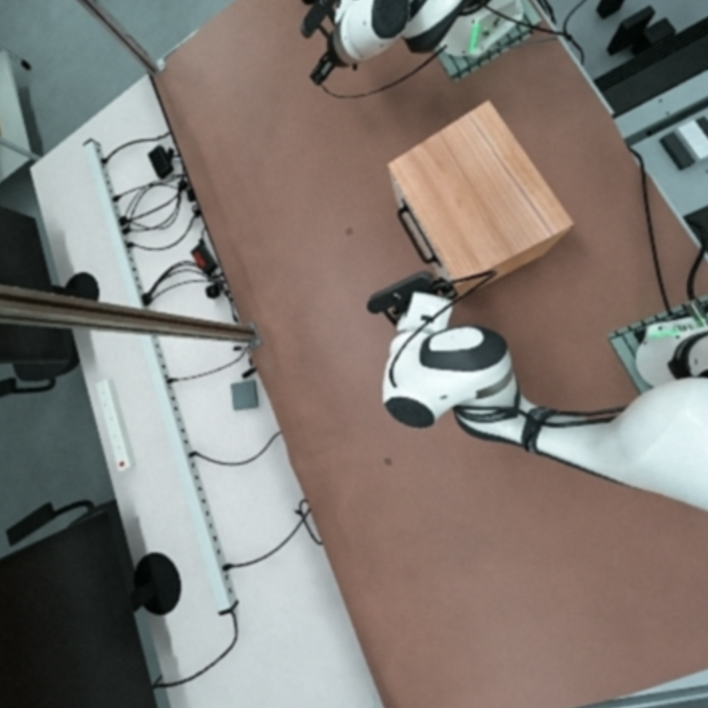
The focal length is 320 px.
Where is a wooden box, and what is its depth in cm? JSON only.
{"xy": [482, 221], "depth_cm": 71.3}
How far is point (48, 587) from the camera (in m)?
0.836
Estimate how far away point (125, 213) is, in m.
1.264
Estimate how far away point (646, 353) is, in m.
0.747
